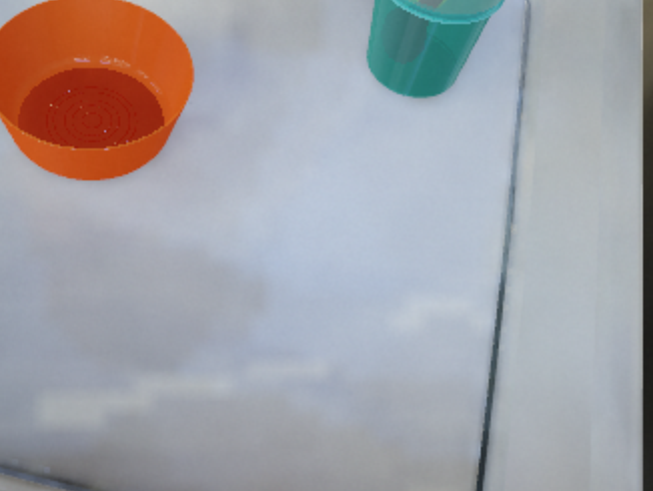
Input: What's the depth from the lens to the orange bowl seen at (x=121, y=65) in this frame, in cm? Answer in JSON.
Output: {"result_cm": 61.4}
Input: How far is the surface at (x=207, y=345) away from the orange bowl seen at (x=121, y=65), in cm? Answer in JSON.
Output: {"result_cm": 20.4}
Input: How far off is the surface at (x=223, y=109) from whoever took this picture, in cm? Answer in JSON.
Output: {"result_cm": 61.3}
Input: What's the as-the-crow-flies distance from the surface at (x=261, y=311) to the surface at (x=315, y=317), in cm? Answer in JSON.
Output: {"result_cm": 3.0}
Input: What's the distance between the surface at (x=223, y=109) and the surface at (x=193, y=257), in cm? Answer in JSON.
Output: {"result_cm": 11.3}
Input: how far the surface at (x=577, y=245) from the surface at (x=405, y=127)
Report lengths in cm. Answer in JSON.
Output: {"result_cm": 13.1}
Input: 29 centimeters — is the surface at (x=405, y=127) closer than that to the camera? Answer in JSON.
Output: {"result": false}
